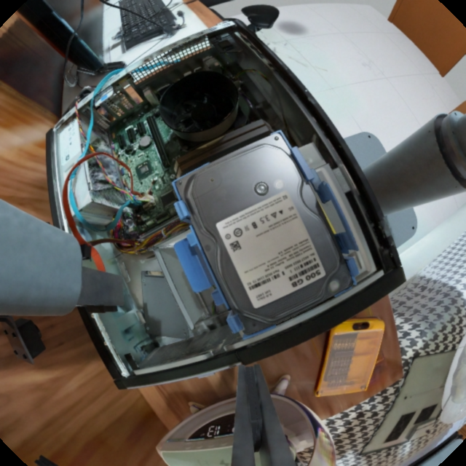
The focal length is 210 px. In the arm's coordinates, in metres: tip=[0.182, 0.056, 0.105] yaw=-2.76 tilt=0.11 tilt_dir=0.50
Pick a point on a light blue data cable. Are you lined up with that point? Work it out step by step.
Light blue data cable: at (86, 223)
Spot straight below the gripper: (252, 340)
Offset right in the image ≈ -0.198 m
Offset up in the image ≈ 0.117 m
Image right, in the arm's axes = (cos(yaw), sin(yaw)) = (cos(-2.76), sin(-2.76)) = (-0.928, -0.372)
Image up, in the arm's axes = (-sin(yaw), cos(yaw)) = (0.372, -0.928)
Move = offset right × image right + offset up × image up = -0.198 × (-0.928, -0.372) + 0.117 × (0.372, -0.928) = (0.227, -0.035) m
New position = tip + move = (0.182, 0.056) + (0.227, -0.035) = (0.409, 0.021) m
Length of the move = √(0.227² + (-0.035)²) = 0.230 m
Lined up (within 0.02 m)? 0.230 ≥ 0.02, so no
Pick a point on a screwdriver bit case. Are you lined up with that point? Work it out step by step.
Screwdriver bit case: at (354, 348)
Spot straight below the gripper: (252, 340)
Offset right in the image ≈ 0.148 m
Offset up in the image ≈ -0.060 m
Image right, in the arm's axes = (cos(yaw), sin(yaw)) = (cos(-2.76), sin(-2.76)) = (-0.928, -0.372)
Image up, in the arm's axes = (-sin(yaw), cos(yaw)) = (0.372, -0.928)
Move = offset right × image right + offset up × image up = 0.148 × (-0.928, -0.372) + (-0.060) × (0.372, -0.928) = (-0.160, 0.001) m
New position = tip + move = (0.182, 0.056) + (-0.160, 0.001) = (0.022, 0.057) m
Length of the move = √((-0.160)² + 0.001²) = 0.160 m
Lined up (within 0.02 m)? 0.160 ≥ 0.02, so no
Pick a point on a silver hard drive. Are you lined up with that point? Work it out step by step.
Silver hard drive: at (288, 237)
Spot straight below the gripper: (252, 340)
Offset right in the image ≈ 0.029 m
Offset up in the image ≈ 0.098 m
Image right, in the arm's axes = (cos(yaw), sin(yaw)) = (cos(-2.76), sin(-2.76)) = (-0.928, -0.372)
Image up, in the arm's axes = (-sin(yaw), cos(yaw)) = (0.372, -0.928)
Move = offset right × image right + offset up × image up = 0.029 × (-0.928, -0.372) + 0.098 × (0.372, -0.928) = (0.010, -0.102) m
New position = tip + move = (0.182, 0.056) + (0.010, -0.102) = (0.192, -0.046) m
Length of the move = √(0.010² + (-0.102)²) = 0.102 m
Lined up (within 0.02 m)? 0.102 ≥ 0.02, so no
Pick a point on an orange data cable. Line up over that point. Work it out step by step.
Orange data cable: at (65, 206)
Spot straight below the gripper: (252, 340)
Offset right in the image ≈ -0.153 m
Offset up in the image ≈ 0.124 m
Image right, in the arm's axes = (cos(yaw), sin(yaw)) = (cos(-2.76), sin(-2.76)) = (-0.928, -0.372)
Image up, in the arm's axes = (-sin(yaw), cos(yaw)) = (0.372, -0.928)
Move = offset right × image right + offset up × image up = -0.153 × (-0.928, -0.372) + 0.124 × (0.372, -0.928) = (0.188, -0.058) m
New position = tip + move = (0.182, 0.056) + (0.188, -0.058) = (0.370, -0.002) m
Length of the move = √(0.188² + (-0.058)²) = 0.197 m
Lined up before moving (within 0.02 m)? 0.197 ≥ 0.02, so no
